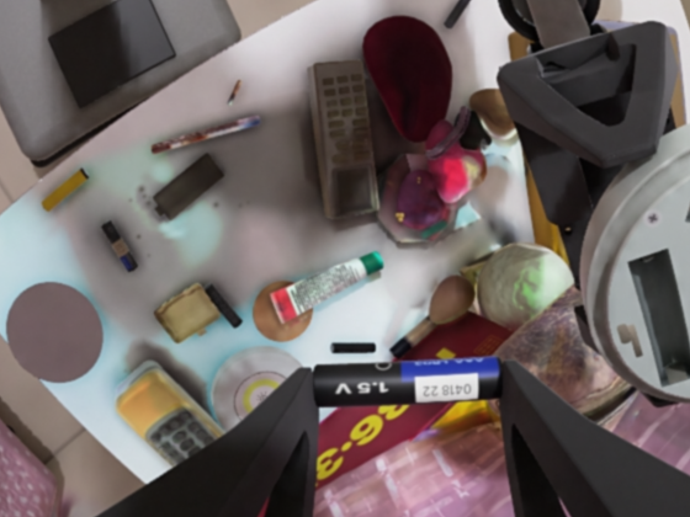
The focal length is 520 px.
> How far into the scene is point column 54, row 123, counting from the camera?
~80.1 cm
> Depth check: is point column 551, row 340 in front of point column 417, row 185 from the camera's point of view? Write 1 for yes and 0 for no.
1
> Estimate depth: point column 362, row 192.
~44.3 cm
> Which is farther out, the round cover @ column 58, row 336 or point column 251, row 443?
the round cover @ column 58, row 336
> I'm wondering how far the round cover @ column 58, row 336 is from point column 417, row 185.
~33.9 cm
> What distance is point column 309, row 431 from the camera at?
~10.7 cm
